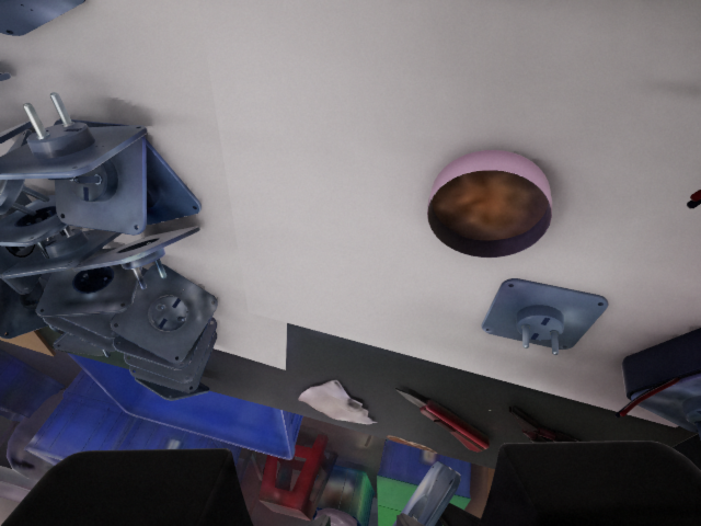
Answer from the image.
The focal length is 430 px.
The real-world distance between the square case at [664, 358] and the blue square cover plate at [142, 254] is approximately 13.1 in.
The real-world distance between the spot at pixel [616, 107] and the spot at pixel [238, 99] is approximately 6.9 in.
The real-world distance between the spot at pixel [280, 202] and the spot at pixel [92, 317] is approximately 7.9 in.
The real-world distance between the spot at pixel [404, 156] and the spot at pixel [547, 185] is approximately 2.8 in.
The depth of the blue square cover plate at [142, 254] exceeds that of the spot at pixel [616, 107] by 3.2 in.
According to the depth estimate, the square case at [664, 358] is 10.8 in from the camera.
